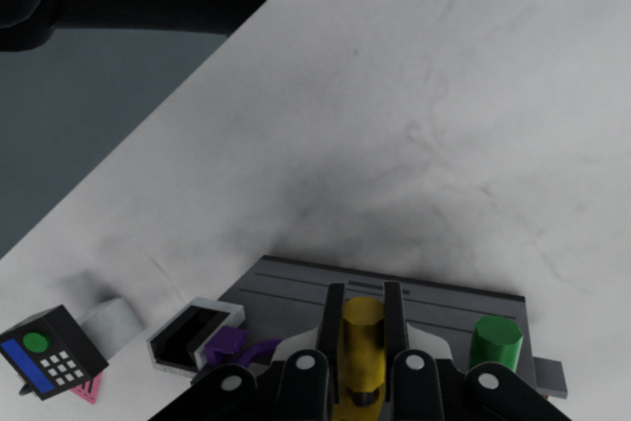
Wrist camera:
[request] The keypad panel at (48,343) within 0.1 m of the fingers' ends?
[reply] no
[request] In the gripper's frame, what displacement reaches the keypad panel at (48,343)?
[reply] left 0.208 m; down 0.090 m; forward 0.075 m
